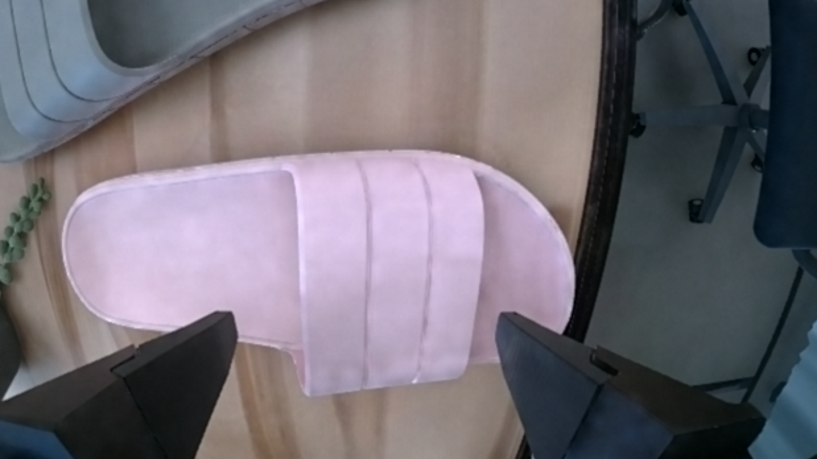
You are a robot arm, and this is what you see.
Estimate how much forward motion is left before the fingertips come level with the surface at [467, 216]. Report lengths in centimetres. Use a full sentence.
Looking down the gripper's axis, the fingertips are behind the surface at [467, 216] by 4.0 centimetres.

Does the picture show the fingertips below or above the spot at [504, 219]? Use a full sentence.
The fingertips appear below the spot at [504, 219] in the picture.

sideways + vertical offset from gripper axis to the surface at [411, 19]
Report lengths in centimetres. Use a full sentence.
The in-plane displacement from the gripper axis to the surface at [411, 19] amounts to 2.0 centimetres to the right and 8.9 centimetres up.

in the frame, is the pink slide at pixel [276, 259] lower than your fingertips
No.

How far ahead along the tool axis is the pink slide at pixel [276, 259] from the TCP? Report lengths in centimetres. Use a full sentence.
Along the tool axis, the pink slide at pixel [276, 259] sits beyond the tool tip by 5.8 centimetres.

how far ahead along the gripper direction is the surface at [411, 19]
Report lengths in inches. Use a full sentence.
Counting only the direction the gripper points, the surface at [411, 19] is ahead of the jaw tips by 3.7 inches.

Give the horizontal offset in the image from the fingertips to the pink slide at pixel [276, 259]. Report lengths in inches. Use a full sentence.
The left/right gap between the gripper fingers and the pink slide at pixel [276, 259] measures 1.5 inches to the left.

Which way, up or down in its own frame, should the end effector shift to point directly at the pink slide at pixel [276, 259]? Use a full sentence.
To aim directly at the pink slide at pixel [276, 259], the end effector must shift, in its own frame, down.

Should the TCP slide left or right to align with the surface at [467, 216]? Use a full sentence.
To bring the tool in line with the surface at [467, 216], nudge it right.

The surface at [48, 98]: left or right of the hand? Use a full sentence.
In the photo, the surface at [48, 98] is found to the left of the gripper.

